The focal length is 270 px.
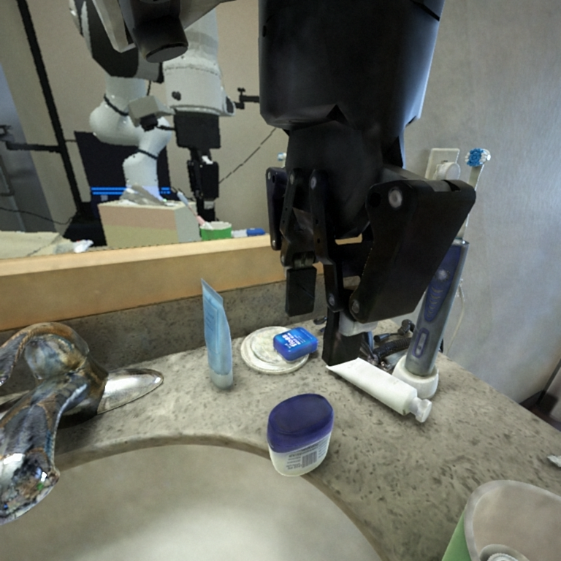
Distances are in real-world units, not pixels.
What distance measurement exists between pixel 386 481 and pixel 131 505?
278 mm

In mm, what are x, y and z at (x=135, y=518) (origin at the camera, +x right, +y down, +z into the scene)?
(-161, 264, 296)

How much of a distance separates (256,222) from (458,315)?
1.992ft

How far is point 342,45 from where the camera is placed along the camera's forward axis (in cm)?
9.1

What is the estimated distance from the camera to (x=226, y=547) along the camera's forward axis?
277 millimetres

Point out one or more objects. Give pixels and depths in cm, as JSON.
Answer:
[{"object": "faucet", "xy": [51, 339], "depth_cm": 22.6}, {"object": "white tube", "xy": [365, 377], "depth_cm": 29.6}, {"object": "light blue tube", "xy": [220, 330], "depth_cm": 26.7}, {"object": "purple capped small container", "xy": [307, 448], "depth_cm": 20.7}, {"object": "electric toothbrush", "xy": [427, 340], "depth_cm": 27.7}, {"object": "blue floss container", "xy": [290, 340], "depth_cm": 34.8}]

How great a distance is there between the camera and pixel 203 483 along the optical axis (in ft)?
0.990

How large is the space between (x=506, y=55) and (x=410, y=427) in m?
0.576

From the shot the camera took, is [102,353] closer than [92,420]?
No

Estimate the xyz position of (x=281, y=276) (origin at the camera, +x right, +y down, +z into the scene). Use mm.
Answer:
(2, -6, 382)

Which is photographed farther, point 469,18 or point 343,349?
point 469,18

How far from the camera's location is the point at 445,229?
91 mm

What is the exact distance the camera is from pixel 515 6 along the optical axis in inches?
15.56

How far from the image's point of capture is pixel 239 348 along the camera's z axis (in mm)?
371

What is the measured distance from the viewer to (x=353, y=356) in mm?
157

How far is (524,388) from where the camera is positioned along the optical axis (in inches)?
45.90

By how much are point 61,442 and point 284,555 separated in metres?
0.234

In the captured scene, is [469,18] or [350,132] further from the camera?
[469,18]
